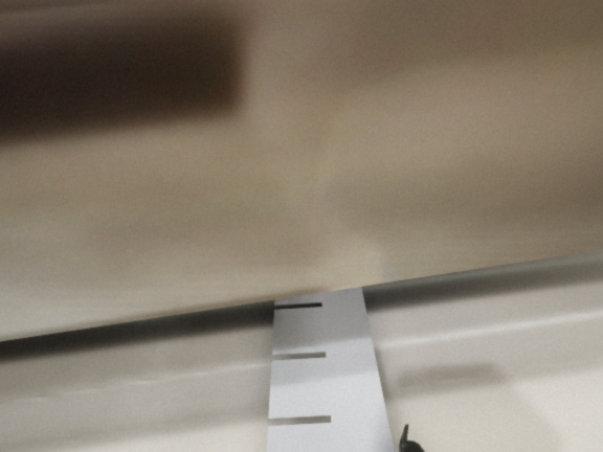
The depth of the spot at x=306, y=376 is 11.4 cm.
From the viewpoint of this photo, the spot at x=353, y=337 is 12.4 cm away.
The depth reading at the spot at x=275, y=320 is 13.1 cm.
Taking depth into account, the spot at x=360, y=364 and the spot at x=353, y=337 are 1.0 cm apart.
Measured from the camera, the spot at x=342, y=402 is 10.6 cm away.
